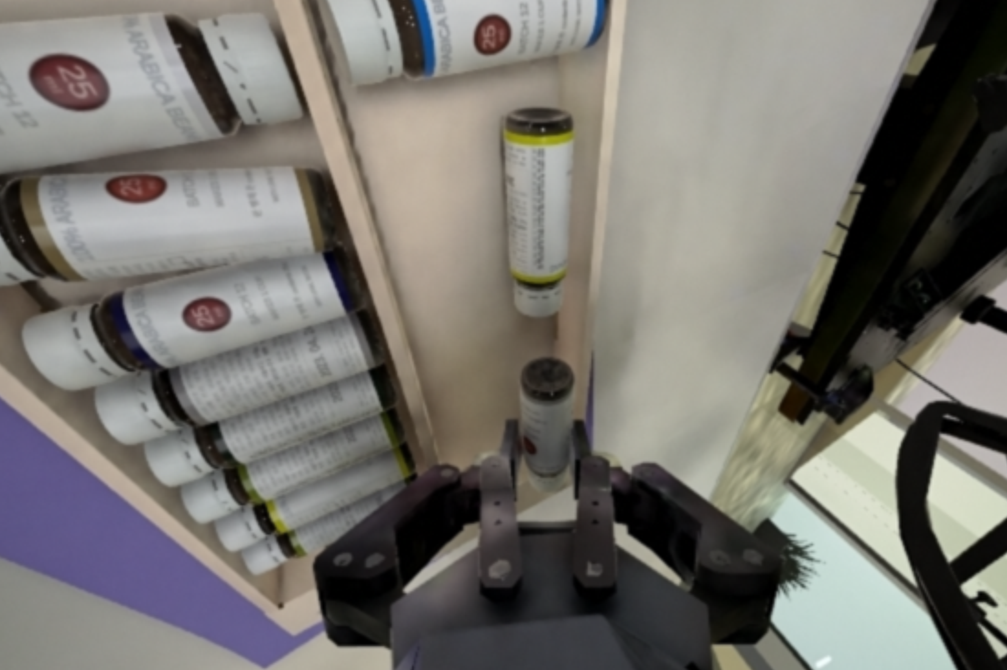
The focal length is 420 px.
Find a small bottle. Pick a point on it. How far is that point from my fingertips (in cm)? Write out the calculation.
Where the fingertips would meet: pixel (546, 438), depth ≈ 21.3 cm
Small bottle: pixel (548, 440), depth ≈ 19.1 cm
Forward = object depth - fingertip depth = 19.1 - 21.3 = -2.2 cm
Right of the fingertips ≈ 0.1 cm
Down from the fingertips ≈ -0.3 cm
Distance = √(forward² + right² + down²) = √((-2.2)² + 0.1² + (-0.3)²) = 2.2 cm
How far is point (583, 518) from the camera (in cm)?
13.0
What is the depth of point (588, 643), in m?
0.08
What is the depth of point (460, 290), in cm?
18.3
